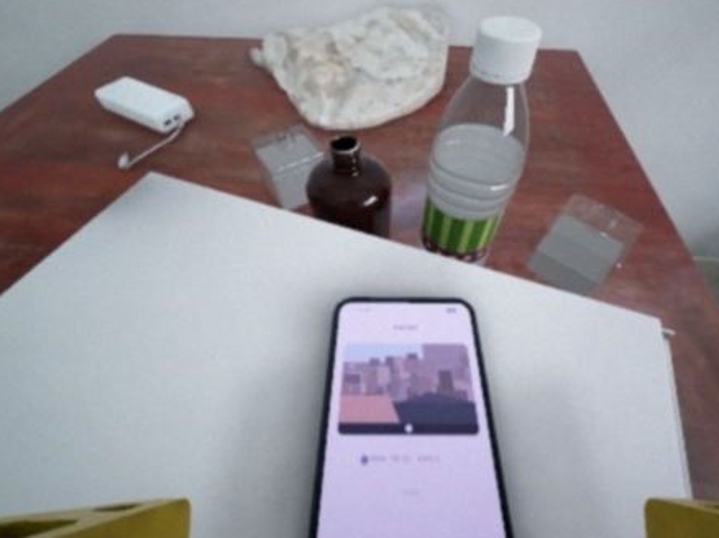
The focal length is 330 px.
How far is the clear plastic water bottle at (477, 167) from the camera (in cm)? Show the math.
True size ~ 6.2 cm
Opposite edges: (430, 154), (518, 179)
Size in the image = sqrt((518 - 430)**2 + (179 - 154)**2) = 91 px
Distance = focal length * true size / size in the image = 330 * 6.2 / 91 = 22.5 cm
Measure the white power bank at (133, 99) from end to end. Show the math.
True size ~ 15.2 cm
Opposite edges: (102, 87), (187, 120)
Size in the image = sqrt((187 - 102)**2 + (120 - 87)**2) = 91 px
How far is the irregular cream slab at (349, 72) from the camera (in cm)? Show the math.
True size ~ 29.7 cm
Opposite edges: (283, 88), (447, 50)
Size in the image = sqrt((447 - 283)**2 + (88 - 50)**2) = 168 px
Distance = focal length * true size / size in the image = 330 * 29.7 / 168 = 58.3 cm
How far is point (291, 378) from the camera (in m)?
0.160
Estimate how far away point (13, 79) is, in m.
0.864
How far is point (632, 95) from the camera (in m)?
0.772
